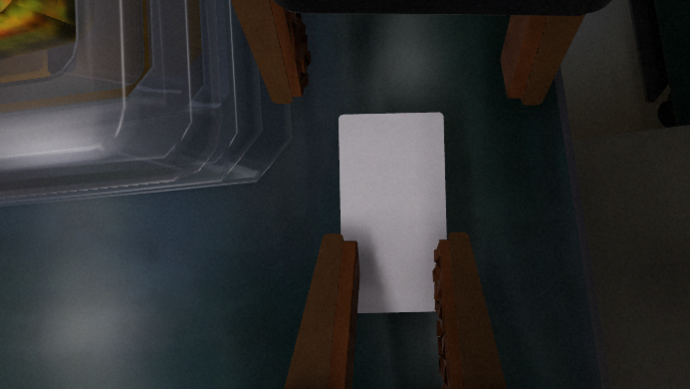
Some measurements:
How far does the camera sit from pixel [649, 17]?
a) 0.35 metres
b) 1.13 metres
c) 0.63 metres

c

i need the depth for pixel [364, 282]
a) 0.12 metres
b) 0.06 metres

a

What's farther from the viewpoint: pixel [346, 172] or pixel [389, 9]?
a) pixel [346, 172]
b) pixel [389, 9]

a

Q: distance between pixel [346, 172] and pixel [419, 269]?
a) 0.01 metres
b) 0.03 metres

b

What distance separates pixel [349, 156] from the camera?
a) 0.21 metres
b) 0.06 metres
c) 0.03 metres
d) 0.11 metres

d

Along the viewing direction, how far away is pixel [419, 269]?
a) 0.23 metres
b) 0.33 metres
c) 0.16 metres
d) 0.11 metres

d

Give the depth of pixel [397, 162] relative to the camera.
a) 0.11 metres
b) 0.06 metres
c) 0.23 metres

a

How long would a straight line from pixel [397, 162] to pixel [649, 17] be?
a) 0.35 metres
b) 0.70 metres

b

